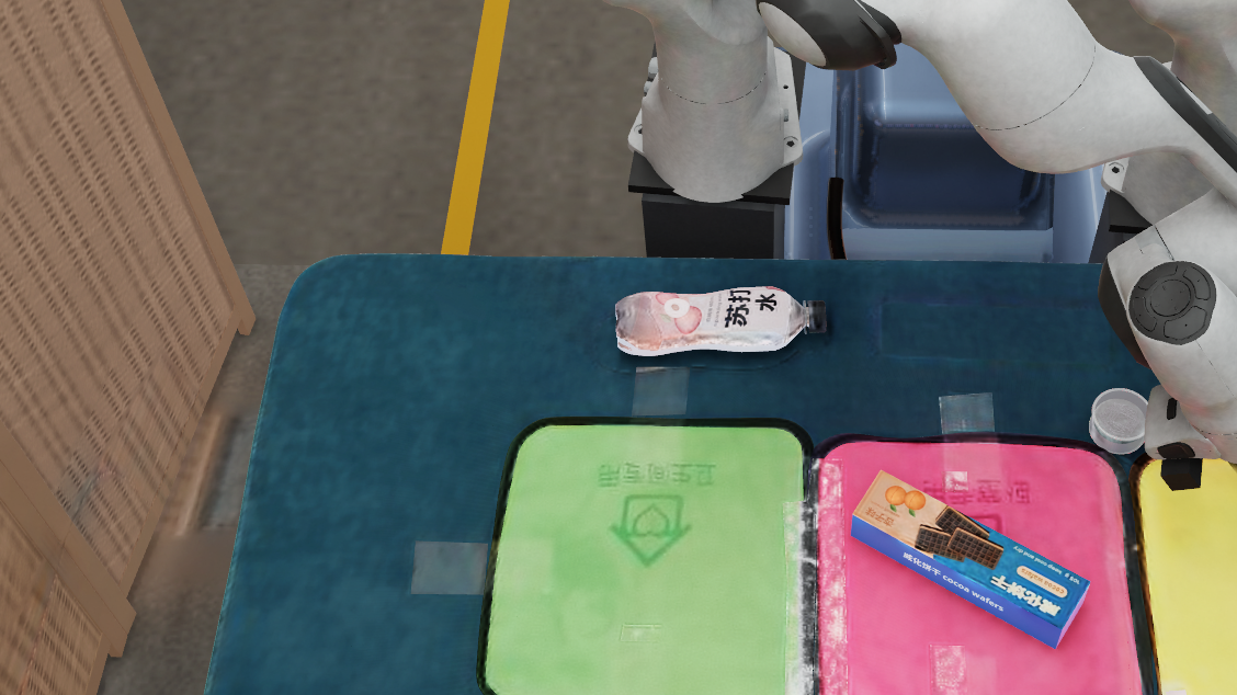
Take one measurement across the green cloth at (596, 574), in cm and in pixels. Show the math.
Real size ≈ 36.9 cm
Opposite edges: (412, 574), (815, 574)
Size in pixels = 815 - 412 = 403 px
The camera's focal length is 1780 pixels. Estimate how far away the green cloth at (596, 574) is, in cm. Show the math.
Distance from the camera = focal length · real size / size in pixels = 1780 · 36.9 / 403 = 163.0 cm
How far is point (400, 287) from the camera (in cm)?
181.0
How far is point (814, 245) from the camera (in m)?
2.252
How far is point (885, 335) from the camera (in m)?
1.761
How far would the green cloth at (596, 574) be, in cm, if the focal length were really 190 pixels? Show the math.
Distance from the camera = focal length · real size / size in pixels = 190 · 36.9 / 403 = 17.4 cm
